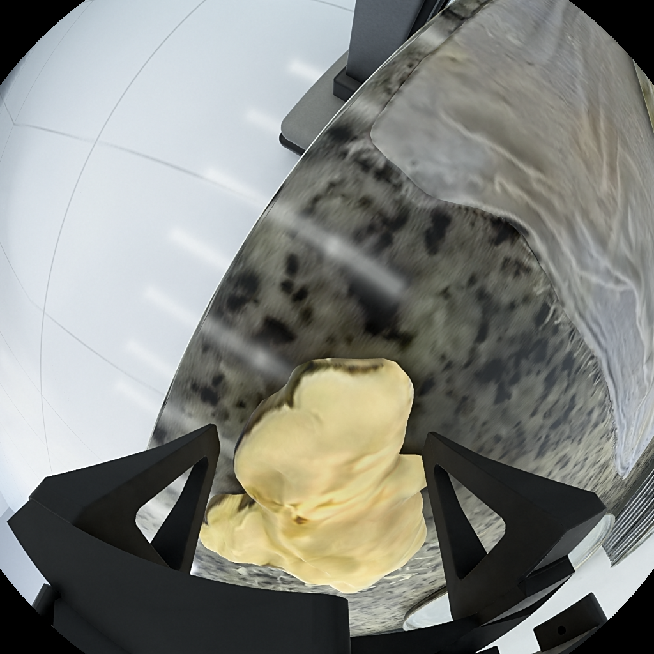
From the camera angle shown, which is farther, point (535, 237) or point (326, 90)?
point (326, 90)

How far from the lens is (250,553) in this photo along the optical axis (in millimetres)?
107

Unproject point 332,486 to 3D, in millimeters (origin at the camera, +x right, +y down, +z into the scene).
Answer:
(2, 56, 88)

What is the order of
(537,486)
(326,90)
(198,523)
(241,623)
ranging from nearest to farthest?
1. (241,623)
2. (537,486)
3. (198,523)
4. (326,90)

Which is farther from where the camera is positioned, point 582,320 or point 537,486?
point 582,320

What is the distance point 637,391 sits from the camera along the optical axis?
0.117m

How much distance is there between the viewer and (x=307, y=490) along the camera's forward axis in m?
0.087

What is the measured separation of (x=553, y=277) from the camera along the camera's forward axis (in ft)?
0.305

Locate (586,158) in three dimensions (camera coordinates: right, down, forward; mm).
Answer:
(123, -80, 74)

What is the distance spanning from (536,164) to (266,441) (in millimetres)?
152

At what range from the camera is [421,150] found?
0.080 meters

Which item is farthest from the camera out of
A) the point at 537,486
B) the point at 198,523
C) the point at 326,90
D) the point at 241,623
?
the point at 326,90

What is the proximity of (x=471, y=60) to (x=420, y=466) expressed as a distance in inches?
7.03

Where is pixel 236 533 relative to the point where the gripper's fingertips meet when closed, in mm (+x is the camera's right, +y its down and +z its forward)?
(-44, 56, 1)

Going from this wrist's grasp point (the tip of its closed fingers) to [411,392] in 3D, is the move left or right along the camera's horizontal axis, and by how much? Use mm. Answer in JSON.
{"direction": "right", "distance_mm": 32}

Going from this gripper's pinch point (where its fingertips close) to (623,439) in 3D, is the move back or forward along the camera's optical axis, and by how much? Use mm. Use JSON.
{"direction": "forward", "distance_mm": 25}

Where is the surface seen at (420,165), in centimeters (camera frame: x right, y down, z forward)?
(3.2, -5.5, 8.1)

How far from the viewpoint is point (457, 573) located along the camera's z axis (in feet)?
0.205

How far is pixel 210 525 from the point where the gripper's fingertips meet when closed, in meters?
0.087

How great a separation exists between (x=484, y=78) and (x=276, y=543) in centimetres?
22.3

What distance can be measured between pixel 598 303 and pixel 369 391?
13.0cm

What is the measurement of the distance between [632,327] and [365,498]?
189 millimetres

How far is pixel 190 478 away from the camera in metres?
0.088

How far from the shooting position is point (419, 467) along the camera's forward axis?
113mm

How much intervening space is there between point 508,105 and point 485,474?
0.441 ft

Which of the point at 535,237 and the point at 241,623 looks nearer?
the point at 241,623

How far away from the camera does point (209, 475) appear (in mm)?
94
